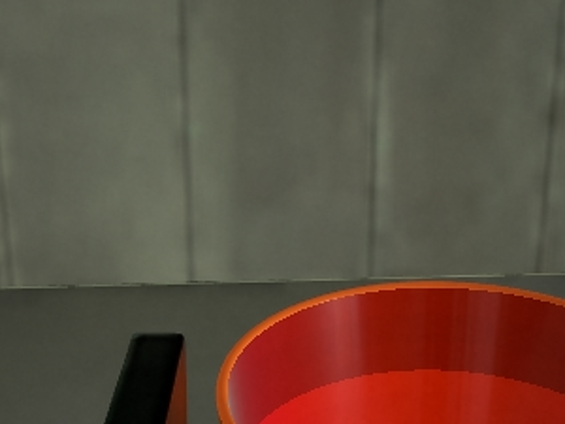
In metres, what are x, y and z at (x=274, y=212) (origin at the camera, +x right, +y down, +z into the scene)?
(-0.003, 0.000, 0.404)

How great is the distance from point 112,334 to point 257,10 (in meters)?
0.117

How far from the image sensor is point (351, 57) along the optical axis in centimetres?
38.6

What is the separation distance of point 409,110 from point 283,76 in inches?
1.79

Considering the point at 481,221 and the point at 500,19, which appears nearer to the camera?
the point at 500,19

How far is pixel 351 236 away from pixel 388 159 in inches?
1.25

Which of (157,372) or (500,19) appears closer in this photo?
(157,372)

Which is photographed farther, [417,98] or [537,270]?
[537,270]

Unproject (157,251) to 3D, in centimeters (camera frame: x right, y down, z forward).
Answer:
(-4.5, 1.4, 40.7)

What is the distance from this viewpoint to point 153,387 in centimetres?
13.8

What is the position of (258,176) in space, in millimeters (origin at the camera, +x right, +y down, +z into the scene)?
(-8, -13, 399)

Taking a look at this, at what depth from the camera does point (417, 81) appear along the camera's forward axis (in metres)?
0.390

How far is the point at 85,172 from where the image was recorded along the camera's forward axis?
39.4 centimetres

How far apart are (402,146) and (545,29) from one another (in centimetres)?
6.2

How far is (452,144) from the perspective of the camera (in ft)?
1.311

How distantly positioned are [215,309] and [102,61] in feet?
0.304

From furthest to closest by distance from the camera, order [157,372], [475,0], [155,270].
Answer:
[155,270] → [475,0] → [157,372]

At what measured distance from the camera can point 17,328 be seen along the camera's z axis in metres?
0.378

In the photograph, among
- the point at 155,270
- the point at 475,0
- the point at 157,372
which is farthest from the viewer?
the point at 155,270

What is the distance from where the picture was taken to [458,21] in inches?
15.10

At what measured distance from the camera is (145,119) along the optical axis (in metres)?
0.389

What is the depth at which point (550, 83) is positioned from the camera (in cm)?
39.4

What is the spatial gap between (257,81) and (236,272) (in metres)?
0.071
